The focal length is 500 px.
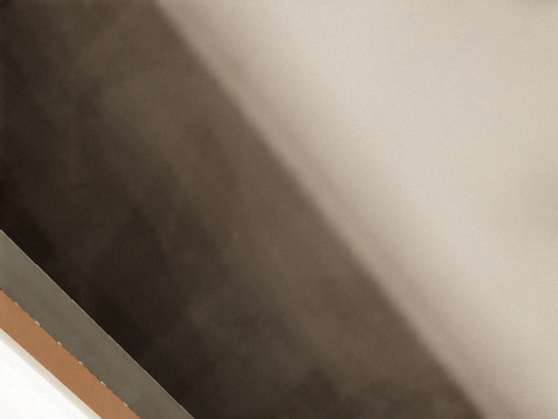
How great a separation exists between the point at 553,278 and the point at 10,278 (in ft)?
1.058

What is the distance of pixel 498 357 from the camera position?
375 mm

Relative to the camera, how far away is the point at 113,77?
0.329 meters

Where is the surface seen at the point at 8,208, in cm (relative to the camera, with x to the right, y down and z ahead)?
(-21.9, -0.1, 40.2)

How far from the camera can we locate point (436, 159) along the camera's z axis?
0.311 meters

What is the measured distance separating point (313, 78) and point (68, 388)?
8.58 inches

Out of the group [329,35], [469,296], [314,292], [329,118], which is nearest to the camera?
[329,35]

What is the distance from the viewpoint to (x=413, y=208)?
1.084 ft

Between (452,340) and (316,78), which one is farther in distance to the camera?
(452,340)

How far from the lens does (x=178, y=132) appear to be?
0.339 m

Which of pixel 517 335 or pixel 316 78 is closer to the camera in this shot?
pixel 316 78

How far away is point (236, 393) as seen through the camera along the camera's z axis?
1.487ft

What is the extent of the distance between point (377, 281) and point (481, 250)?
0.075 meters

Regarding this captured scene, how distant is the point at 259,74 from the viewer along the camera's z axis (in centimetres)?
30.8

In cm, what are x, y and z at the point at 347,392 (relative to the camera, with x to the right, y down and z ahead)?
(5.8, 15.6, 42.4)

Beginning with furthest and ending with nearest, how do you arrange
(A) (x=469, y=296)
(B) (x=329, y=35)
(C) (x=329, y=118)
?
(A) (x=469, y=296) > (C) (x=329, y=118) > (B) (x=329, y=35)

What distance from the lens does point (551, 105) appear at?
11.13 inches

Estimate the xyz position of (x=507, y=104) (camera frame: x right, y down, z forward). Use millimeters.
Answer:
(132, -61, 287)

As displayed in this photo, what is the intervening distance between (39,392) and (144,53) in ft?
0.739

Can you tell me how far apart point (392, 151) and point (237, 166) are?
0.104 meters

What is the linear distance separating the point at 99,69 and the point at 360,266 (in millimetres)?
225

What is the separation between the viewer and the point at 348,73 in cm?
29.7
